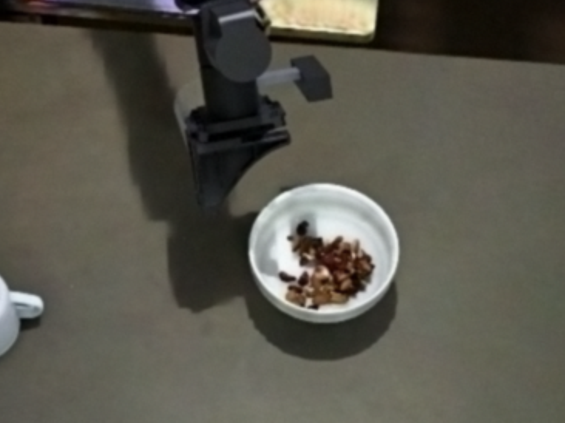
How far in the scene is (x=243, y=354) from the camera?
1.897 m

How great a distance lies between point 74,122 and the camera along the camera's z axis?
2.051 meters

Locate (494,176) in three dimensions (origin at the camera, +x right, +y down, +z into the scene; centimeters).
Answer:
(24.6, -4.0, 202.8)

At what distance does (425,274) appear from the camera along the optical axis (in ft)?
6.419

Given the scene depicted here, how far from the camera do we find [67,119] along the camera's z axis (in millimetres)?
2053

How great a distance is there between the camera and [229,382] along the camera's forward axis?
187.8 cm

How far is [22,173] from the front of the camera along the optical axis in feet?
6.600

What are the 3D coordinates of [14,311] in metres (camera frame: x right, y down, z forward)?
(-0.289, 0.107, 1.881)

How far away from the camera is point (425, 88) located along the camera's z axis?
2.092 metres

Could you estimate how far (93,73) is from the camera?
209.0 centimetres
